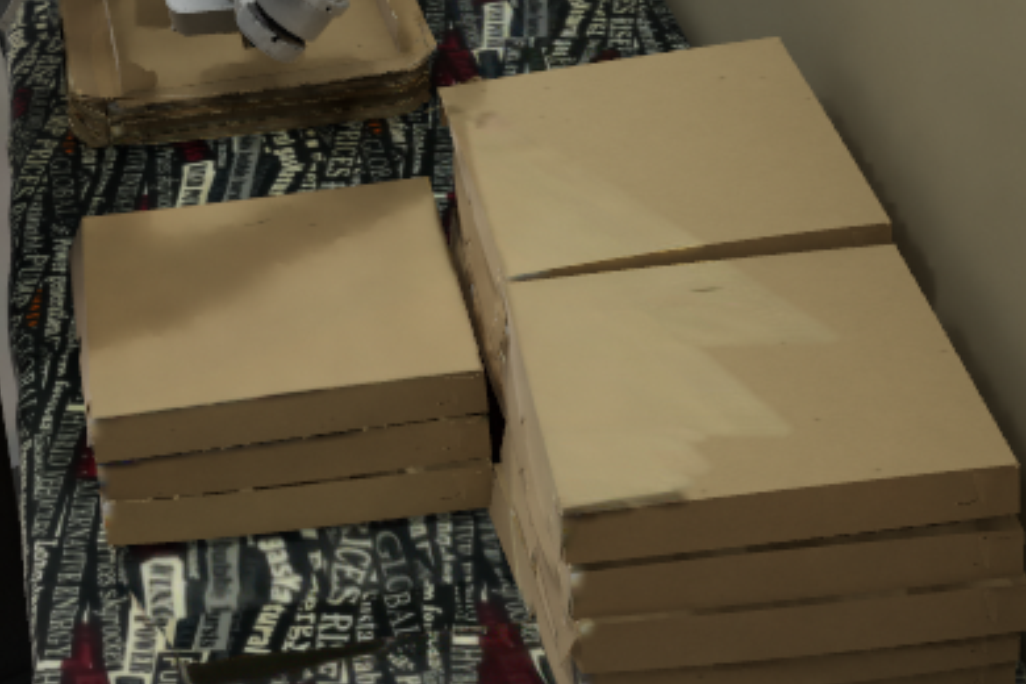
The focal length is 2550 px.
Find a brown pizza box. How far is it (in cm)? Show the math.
Position in the image: (267, 306)
Edges: (76, 341), (462, 295)
Size in pixels = sqrt((462 - 76)^2 + (341 - 295)^2) = 389 px
Real size ≈ 32.7 cm
Distance = focal length * real size / size in pixels = 2550 * 32.7 / 389 = 214.4 cm
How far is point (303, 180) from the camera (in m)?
2.647
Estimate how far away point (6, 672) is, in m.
2.711
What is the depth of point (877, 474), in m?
1.770
